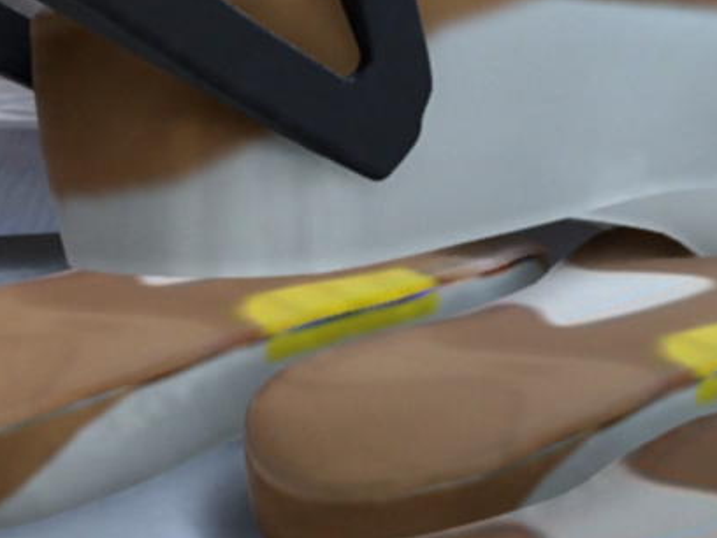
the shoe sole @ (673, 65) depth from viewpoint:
11.1 inches.
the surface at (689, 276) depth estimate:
21.1 inches.
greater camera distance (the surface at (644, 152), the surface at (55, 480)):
The surface at (55, 480).
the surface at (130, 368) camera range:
17.8 inches.
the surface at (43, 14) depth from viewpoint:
10.9 inches.
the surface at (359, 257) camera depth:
10.4 inches.
